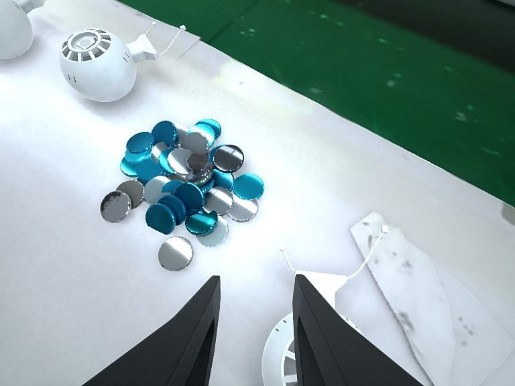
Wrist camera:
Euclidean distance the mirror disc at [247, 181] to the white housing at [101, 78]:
159 mm
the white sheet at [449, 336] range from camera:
203 mm
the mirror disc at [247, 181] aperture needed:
27 mm
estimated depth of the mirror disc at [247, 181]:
256 mm
